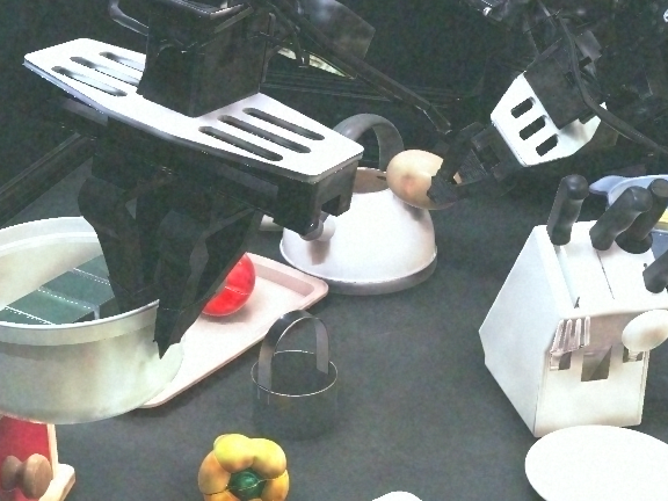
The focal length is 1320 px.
Of pixel (547, 183) and pixel (532, 14), which is a longer way from the camera?
That's pixel (547, 183).
Assess if pixel (496, 383) is at a larger distance from the camera than pixel (106, 1). Answer yes or no.
no
Which is the closer of the two, pixel (370, 100) or pixel (28, 303)?
It looks like pixel (28, 303) is nearer.
Depth of pixel (429, 51) from the viewer in cm?
It's roughly 143.2 cm from the lens.
what's the real distance pixel (370, 100) to pixel (28, 303)
In cm, please.
Somewhere around 83.2 cm.
